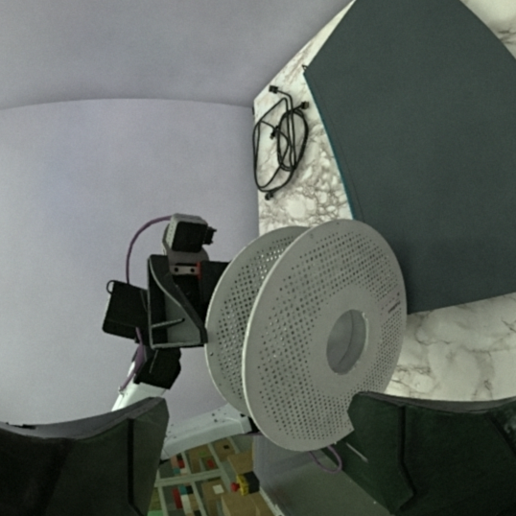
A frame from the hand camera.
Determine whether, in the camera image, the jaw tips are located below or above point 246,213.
Below
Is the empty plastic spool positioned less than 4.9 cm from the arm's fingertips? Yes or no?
No
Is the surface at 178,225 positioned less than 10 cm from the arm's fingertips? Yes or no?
No
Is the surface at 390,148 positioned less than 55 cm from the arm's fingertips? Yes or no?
Yes
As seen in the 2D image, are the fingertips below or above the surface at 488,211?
Below
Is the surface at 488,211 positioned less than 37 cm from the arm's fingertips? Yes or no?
Yes
